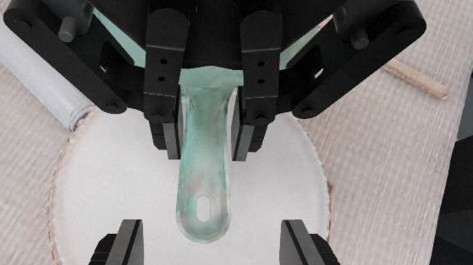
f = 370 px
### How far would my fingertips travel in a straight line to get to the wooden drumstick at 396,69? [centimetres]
39.5 cm

